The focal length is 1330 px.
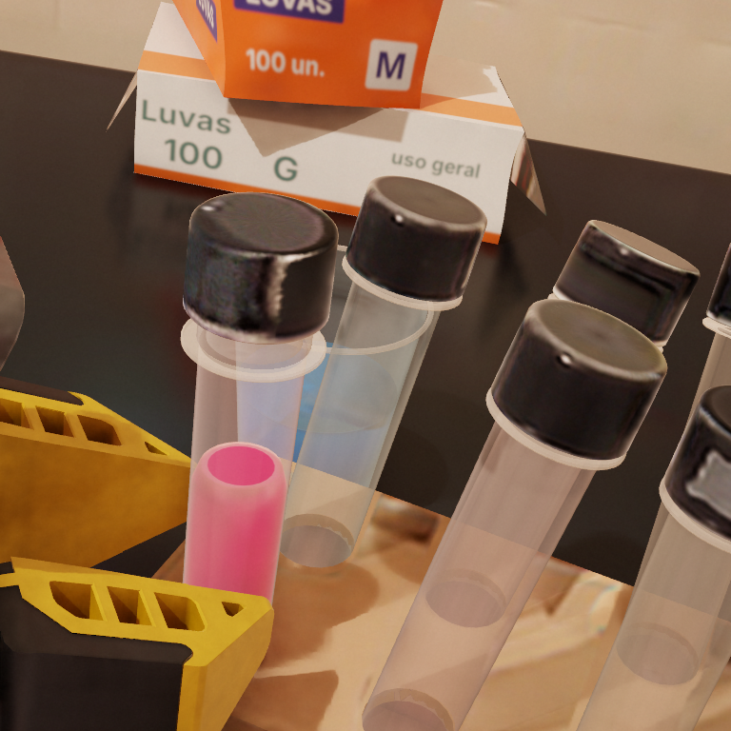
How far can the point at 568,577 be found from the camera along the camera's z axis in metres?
0.365

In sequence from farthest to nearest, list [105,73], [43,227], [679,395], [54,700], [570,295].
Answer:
[105,73] > [43,227] > [679,395] > [570,295] > [54,700]

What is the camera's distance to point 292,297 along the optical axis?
26.2 centimetres

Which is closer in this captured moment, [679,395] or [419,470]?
[419,470]

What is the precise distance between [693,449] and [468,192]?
0.425m

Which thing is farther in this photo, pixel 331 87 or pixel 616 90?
pixel 616 90

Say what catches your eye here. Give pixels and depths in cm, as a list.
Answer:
- black tube cap [239, 283]: 25.9 cm

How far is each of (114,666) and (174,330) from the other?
332mm

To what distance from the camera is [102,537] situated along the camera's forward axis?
32.4cm

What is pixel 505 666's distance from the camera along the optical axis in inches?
13.09

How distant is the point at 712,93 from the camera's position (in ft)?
2.948

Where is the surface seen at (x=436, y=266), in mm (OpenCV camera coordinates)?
(17, -23, 311)

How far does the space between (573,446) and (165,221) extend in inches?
16.70

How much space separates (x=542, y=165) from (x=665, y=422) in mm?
250

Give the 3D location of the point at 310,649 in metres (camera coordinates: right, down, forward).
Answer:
(-0.013, 0.070, 0.327)

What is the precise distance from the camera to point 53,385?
526mm

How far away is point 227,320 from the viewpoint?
263mm

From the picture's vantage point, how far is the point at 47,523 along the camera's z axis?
0.314 meters
